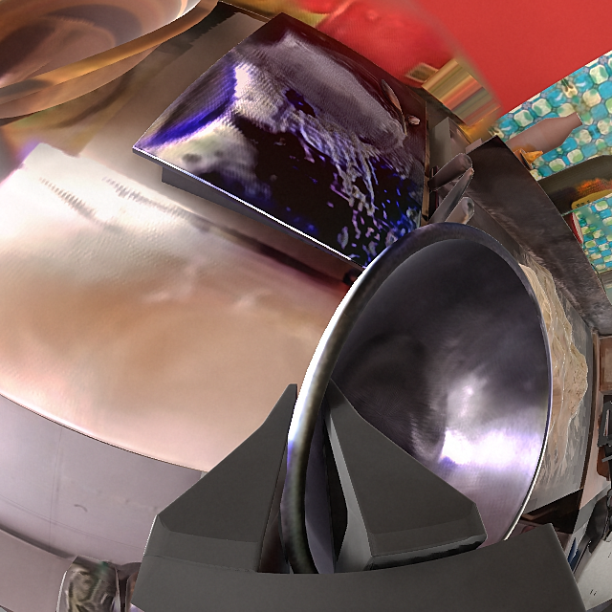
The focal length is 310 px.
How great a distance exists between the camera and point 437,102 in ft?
1.567

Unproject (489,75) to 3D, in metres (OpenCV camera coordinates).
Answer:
(0.331, -0.417, 0.375)

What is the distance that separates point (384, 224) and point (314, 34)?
33.6 centimetres

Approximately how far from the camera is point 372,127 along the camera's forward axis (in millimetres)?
336

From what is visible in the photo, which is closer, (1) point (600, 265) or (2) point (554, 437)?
(2) point (554, 437)

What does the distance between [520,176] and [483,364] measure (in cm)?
42.1

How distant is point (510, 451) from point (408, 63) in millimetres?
599

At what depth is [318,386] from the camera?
2.98 inches

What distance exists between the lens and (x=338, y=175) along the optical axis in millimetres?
292

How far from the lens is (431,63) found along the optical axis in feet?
1.313

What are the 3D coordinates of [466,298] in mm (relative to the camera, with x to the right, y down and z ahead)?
(92, -4, 161)

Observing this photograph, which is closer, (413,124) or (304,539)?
(304,539)

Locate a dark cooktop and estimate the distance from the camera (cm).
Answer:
(312,165), 28.1 cm

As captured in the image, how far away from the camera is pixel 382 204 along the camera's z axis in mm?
312

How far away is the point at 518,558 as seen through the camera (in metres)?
0.028

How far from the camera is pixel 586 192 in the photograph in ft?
1.182

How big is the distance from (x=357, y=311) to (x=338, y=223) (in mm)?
212

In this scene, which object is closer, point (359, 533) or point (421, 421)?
point (359, 533)
